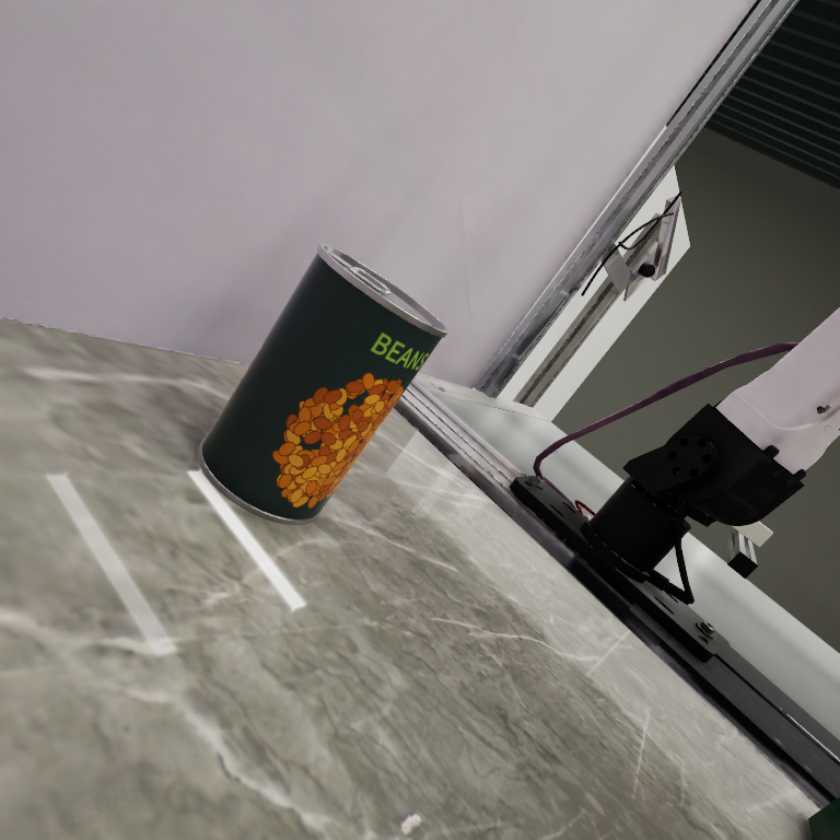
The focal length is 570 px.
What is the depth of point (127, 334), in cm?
39.5
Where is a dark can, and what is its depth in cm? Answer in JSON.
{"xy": [371, 339], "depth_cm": 22.3}
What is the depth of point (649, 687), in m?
0.340
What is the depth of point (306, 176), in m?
0.414
